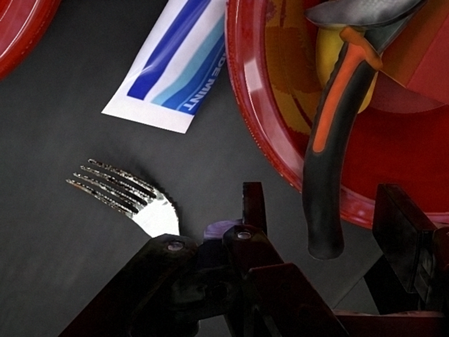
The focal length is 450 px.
The remaining forward travel before the fingers are even with the point at (433, 112) is 6.8 cm.
The arm's lateral step to align the jaws with the point at (299, 47) is 0.3 cm left.
Projected onto the approach axis, the distance from the fingertips to the silver fork comes to 6.9 cm.
